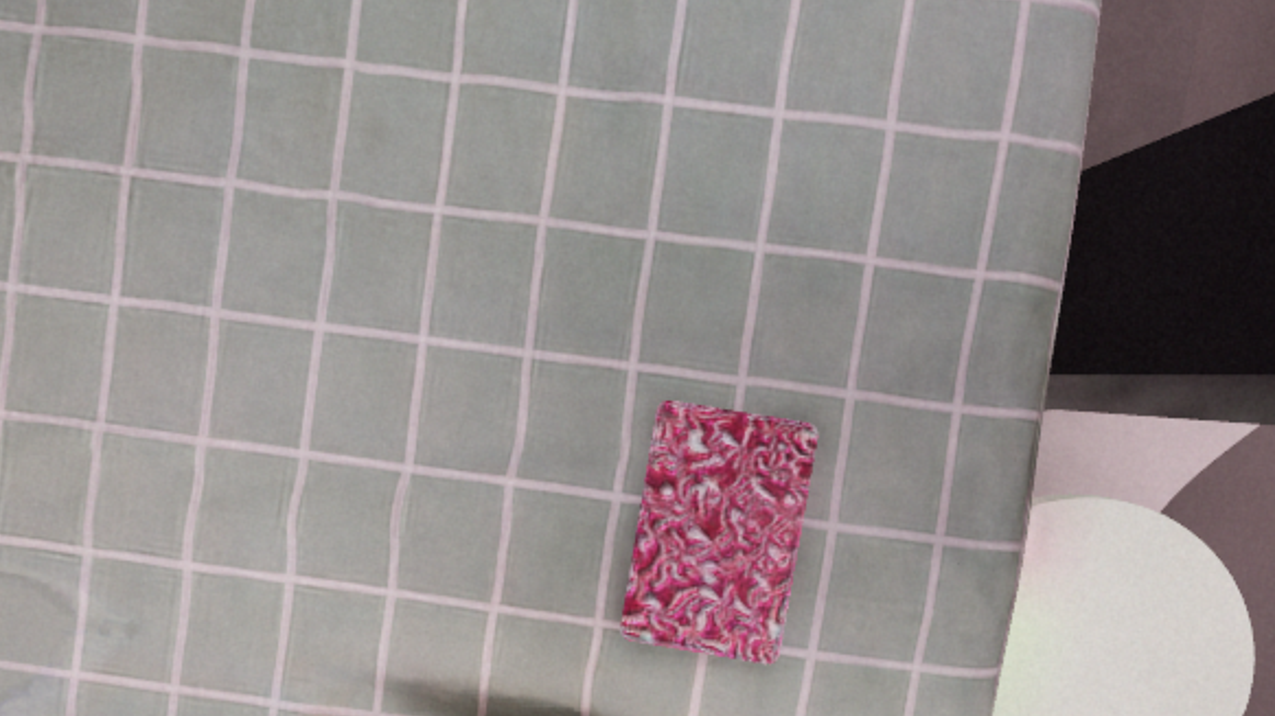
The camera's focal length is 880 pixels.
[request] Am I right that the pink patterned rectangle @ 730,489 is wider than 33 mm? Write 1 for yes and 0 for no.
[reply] 1
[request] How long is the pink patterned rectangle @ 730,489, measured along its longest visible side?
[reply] Approx. 86 mm.
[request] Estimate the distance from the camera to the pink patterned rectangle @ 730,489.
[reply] Approx. 311 mm.
